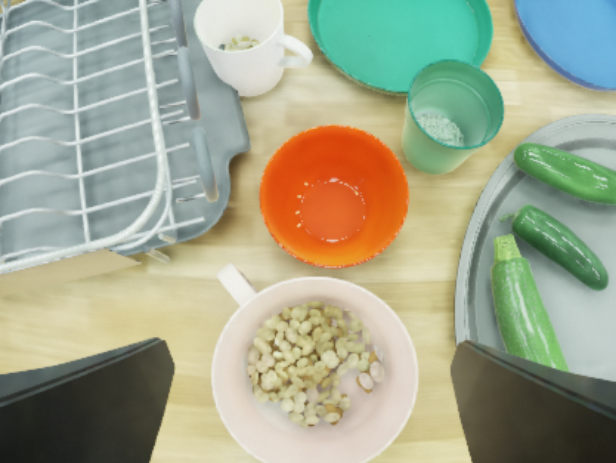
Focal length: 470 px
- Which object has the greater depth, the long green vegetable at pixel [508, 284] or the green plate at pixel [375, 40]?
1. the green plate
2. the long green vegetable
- 1. the green plate
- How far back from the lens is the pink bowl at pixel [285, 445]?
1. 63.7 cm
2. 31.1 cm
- 2. 31.1 cm
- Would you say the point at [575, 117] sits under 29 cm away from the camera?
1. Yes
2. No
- 2. No
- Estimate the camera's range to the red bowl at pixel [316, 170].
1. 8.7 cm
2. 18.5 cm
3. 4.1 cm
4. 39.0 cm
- 4. 39.0 cm
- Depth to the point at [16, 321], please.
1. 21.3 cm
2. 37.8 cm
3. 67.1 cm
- 2. 37.8 cm
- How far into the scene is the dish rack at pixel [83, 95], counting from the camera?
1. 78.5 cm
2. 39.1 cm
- 2. 39.1 cm
